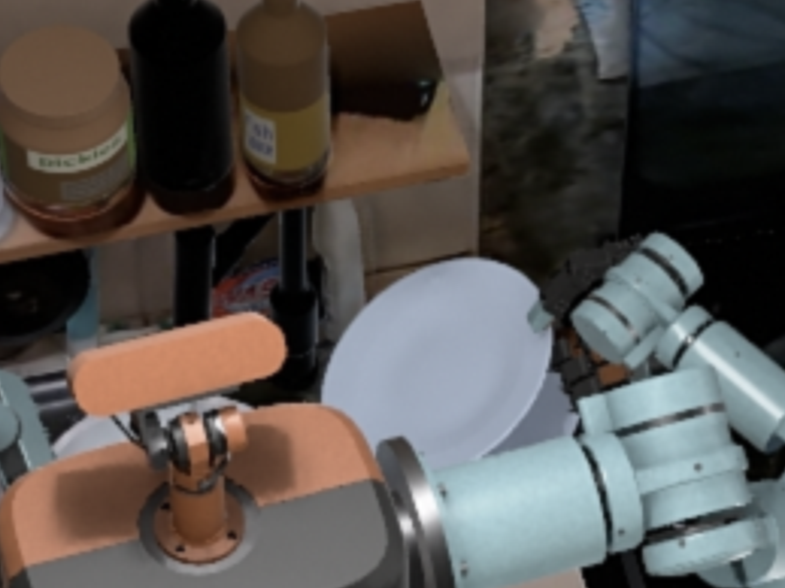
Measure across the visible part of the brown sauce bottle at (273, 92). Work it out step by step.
Actual size: about 7.5 cm
Edges: (239, 94), (326, 90)
Apparent size = sqrt((326 - 239)^2 + (94 - 90)^2) = 87 px
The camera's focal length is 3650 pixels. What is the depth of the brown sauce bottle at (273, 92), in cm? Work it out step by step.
Depth = focal length * actual size / apparent size = 3650 * 7.5 / 87 = 314.7 cm
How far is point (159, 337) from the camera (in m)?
2.62
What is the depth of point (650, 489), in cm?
282.7
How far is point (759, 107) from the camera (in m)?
3.58
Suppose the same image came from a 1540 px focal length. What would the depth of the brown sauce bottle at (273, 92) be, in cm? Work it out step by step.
Depth = focal length * actual size / apparent size = 1540 * 7.5 / 87 = 132.8 cm
